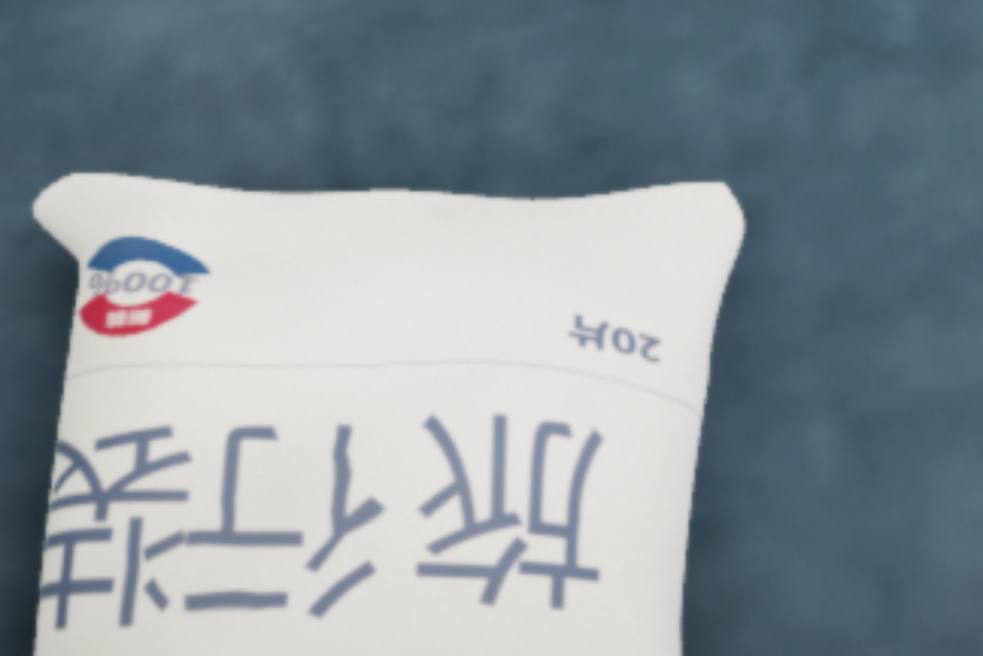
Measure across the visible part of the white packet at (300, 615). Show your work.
Real size ≈ 8.5 cm
Edge pixels: (39, 608), (679, 627)
Size in the image = √((679 − 39)² + (627 − 608)²) = 640 px
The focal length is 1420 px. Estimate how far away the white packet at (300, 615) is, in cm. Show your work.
Distance = focal length × real size ÷ size in the image = 1420 × 8.5 ÷ 640 = 18.9 cm
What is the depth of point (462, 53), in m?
0.258
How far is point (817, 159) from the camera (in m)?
0.250
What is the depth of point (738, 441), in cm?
23.3
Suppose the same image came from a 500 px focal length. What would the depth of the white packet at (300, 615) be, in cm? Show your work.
Distance = focal length × real size ÷ size in the image = 500 × 8.5 ÷ 640 = 6.6 cm
